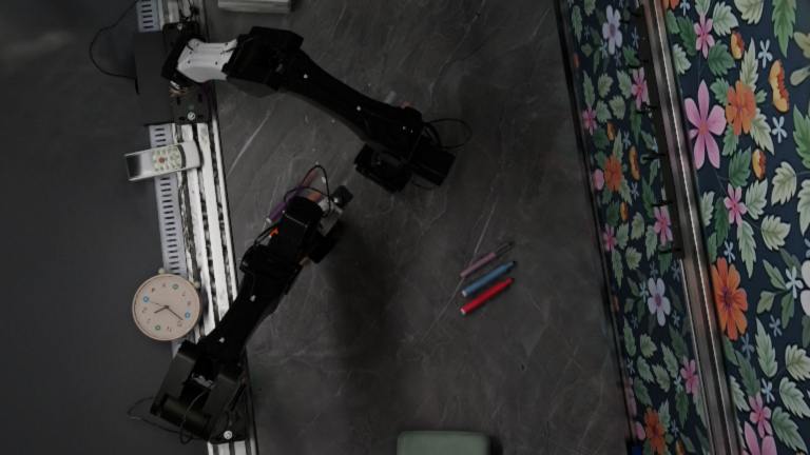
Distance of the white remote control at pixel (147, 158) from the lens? Approx. 1.54 metres.
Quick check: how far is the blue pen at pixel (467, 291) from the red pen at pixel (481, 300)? Approx. 0.03 metres.
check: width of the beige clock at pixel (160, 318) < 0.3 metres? Yep.
